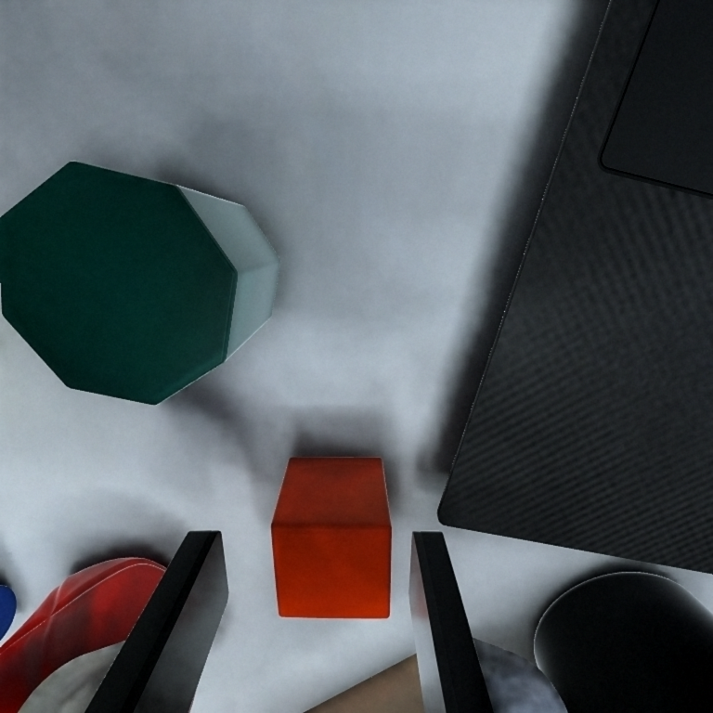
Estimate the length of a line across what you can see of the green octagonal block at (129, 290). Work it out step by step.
Actual span ≈ 3.7 cm
Edge pixels: (105, 395), (156, 180)
Span in the image = √((156 − 105)² + (395 − 180)²) = 221 px
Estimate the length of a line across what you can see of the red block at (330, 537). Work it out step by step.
Actual span ≈ 2.9 cm
Edge pixels: (272, 537), (391, 537)
Span in the image = 391 − 272 = 119 px
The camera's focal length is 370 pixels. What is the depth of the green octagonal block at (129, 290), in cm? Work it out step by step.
Distance from the camera = focal length × actual span / span in the image = 370 × 3.7 / 221 = 6.2 cm
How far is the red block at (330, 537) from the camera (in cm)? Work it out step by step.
Distance from the camera = focal length × actual span / span in the image = 370 × 2.9 / 119 = 9.0 cm
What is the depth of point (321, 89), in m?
0.087
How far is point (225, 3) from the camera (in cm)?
8.2
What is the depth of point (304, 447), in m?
0.115
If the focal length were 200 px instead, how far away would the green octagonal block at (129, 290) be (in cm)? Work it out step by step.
Distance from the camera = focal length × actual span / span in the image = 200 × 3.7 / 221 = 3.3 cm
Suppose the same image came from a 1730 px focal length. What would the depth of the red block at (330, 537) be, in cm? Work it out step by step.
Distance from the camera = focal length × actual span / span in the image = 1730 × 2.9 / 119 = 42.2 cm
